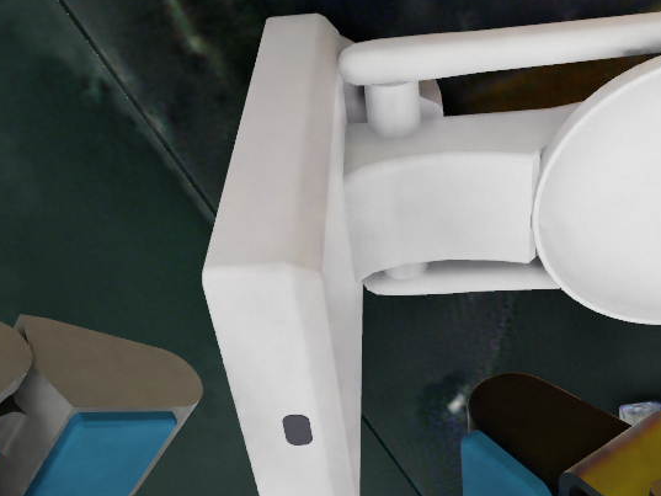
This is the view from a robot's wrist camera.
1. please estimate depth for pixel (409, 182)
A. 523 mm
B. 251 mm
B
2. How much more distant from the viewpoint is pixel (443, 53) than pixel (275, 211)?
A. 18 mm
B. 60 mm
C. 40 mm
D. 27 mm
B
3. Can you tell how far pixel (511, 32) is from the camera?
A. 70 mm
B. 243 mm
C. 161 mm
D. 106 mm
B
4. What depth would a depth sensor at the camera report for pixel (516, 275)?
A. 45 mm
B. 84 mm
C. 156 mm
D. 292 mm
D
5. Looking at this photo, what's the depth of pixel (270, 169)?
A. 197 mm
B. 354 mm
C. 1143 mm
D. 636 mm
A
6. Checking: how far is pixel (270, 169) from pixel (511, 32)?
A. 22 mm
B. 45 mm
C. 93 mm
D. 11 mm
C
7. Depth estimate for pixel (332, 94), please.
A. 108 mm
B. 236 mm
B
